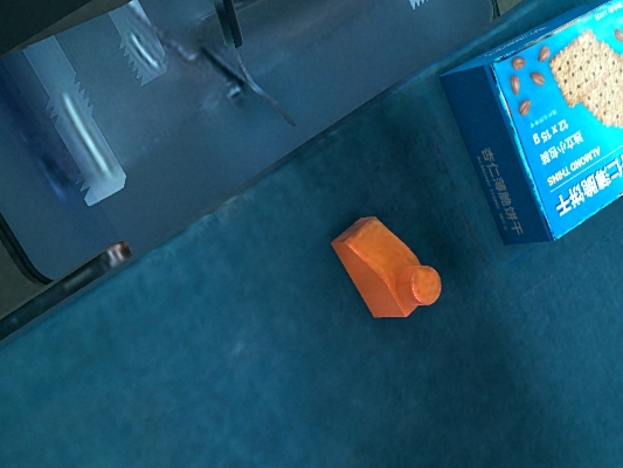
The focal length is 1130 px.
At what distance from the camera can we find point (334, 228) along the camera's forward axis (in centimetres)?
76.3

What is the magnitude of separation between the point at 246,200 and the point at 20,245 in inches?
21.92

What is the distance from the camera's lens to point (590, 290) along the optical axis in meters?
0.898

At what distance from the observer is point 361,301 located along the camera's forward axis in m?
0.772

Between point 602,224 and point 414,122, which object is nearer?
point 414,122

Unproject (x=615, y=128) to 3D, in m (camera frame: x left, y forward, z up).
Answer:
(-0.231, 0.850, 0.080)

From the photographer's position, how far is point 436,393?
0.803 m

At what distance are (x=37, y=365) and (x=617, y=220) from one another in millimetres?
501

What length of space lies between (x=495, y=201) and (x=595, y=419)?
20.1 centimetres

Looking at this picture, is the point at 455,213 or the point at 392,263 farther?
the point at 455,213

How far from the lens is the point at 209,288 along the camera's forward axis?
0.707 metres

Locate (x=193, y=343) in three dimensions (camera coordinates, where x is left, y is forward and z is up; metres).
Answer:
(0.073, 0.698, -0.068)

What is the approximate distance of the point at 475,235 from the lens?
0.833m

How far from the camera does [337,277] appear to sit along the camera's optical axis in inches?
29.98

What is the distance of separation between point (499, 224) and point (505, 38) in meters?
0.145

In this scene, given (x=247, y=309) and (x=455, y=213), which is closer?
(x=247, y=309)

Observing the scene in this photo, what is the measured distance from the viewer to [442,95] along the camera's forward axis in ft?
2.706
